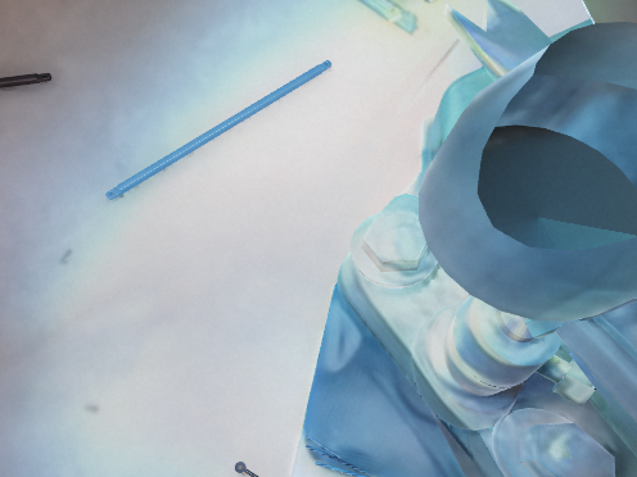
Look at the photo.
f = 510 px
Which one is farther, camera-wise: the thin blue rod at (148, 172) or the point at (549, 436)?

The thin blue rod at (148, 172).

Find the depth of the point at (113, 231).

6.7 inches.

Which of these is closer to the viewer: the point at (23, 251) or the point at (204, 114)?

The point at (23, 251).

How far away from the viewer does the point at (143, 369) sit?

5.9 inches.

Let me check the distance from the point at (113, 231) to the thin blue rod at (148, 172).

0.9 inches.

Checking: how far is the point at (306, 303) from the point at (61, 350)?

3.1 inches.

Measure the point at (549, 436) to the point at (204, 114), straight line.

6.0 inches.

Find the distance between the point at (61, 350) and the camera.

6.0 inches.

